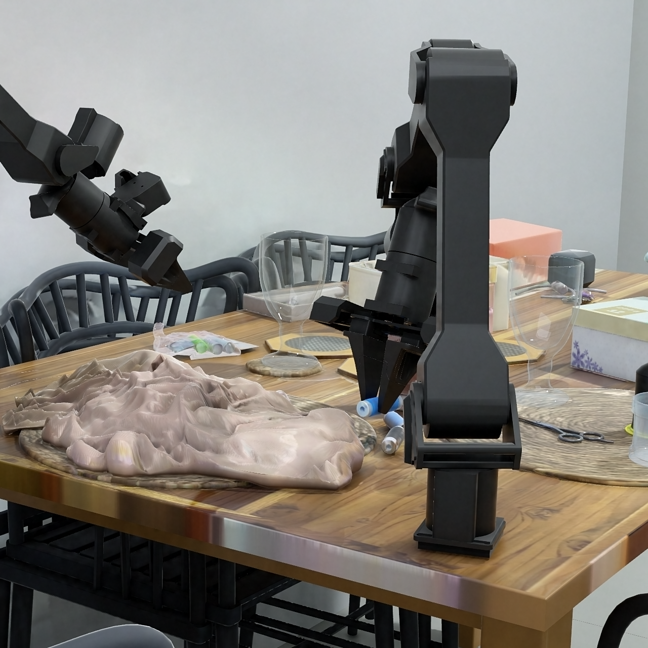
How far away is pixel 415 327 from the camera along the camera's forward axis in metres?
1.374

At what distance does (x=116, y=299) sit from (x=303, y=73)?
0.657m

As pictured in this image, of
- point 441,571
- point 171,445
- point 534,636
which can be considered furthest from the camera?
point 171,445

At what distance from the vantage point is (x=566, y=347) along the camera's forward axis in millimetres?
1916

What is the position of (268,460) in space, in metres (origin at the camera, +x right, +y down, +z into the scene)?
(-0.051, 0.125, 1.300)

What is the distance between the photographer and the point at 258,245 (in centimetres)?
239.5

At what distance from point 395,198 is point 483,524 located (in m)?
0.425

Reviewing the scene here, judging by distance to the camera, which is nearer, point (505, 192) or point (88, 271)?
point (88, 271)

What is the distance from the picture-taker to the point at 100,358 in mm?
1790

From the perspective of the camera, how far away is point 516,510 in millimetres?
1253

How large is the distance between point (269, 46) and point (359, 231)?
47.0 cm

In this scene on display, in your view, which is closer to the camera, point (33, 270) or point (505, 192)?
point (33, 270)

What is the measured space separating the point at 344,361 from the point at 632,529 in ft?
2.070

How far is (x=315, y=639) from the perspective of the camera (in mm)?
2301

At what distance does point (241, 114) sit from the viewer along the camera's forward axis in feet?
7.933

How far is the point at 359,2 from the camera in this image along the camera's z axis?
2681mm

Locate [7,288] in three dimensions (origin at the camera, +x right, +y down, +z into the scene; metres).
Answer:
(-0.447, -0.050, 2.012)

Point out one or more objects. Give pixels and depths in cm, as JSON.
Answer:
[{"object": "wine glass", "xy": [297, 261], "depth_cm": 169.6}, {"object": "crumpled beige cloth", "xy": [311, 449], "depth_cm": 131.3}, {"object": "translucent pink bag", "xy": [219, 343], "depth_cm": 180.4}, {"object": "chair", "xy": [615, 623], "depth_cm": 133.1}]
